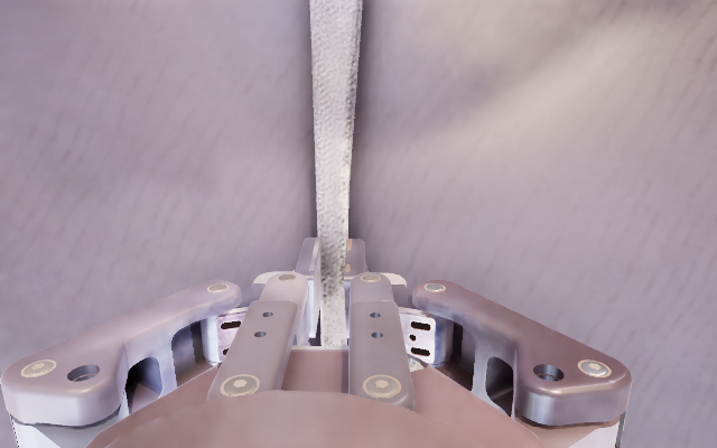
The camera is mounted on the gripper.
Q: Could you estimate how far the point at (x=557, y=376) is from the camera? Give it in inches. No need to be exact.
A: I'd estimate 4 in.
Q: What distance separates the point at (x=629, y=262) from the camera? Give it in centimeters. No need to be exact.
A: That's 20 cm.
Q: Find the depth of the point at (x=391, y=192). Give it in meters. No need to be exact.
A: Estimated at 0.21 m.
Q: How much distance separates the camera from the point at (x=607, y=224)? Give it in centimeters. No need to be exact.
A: Approximately 20 cm.
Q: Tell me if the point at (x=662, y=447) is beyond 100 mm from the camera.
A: yes
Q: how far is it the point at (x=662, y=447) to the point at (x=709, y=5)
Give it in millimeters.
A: ~175 mm
